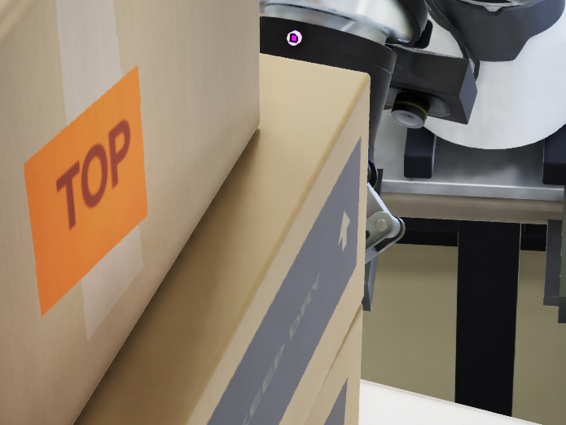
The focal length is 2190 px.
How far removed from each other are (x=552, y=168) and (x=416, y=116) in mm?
756

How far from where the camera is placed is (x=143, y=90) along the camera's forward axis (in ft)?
2.176

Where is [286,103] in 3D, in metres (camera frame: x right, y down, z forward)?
(0.001, -0.040, 0.803)

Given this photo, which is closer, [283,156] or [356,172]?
[283,156]

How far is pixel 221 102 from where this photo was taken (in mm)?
740

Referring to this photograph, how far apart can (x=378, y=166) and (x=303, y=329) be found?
3.724 ft

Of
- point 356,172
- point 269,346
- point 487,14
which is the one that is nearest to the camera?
point 269,346

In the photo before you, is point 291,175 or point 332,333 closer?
point 291,175

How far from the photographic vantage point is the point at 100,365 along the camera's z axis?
2.223ft

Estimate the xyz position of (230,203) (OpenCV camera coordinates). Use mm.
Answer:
(-18, -3, 755)

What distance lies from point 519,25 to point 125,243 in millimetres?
1182

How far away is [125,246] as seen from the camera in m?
0.677

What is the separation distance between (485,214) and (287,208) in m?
1.173

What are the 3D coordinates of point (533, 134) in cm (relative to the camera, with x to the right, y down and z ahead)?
(21.6, -6.7, 189.1)

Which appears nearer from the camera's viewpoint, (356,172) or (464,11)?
(356,172)

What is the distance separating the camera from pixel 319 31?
105.6 centimetres

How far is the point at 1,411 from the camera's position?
60.6cm

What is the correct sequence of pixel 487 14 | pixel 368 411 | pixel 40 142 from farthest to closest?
pixel 487 14
pixel 368 411
pixel 40 142

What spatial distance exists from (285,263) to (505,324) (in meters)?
1.464

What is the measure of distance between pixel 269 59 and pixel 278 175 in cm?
7.3

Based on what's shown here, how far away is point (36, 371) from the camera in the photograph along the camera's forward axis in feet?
2.053

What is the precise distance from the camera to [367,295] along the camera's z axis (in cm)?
183.0

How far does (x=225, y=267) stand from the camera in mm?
728
